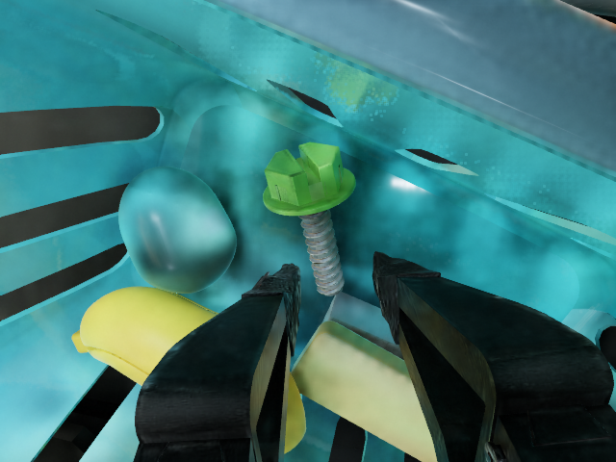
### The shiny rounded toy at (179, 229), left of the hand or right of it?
left

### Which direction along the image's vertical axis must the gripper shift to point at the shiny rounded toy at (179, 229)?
up

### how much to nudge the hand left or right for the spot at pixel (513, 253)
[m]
right by 0.069

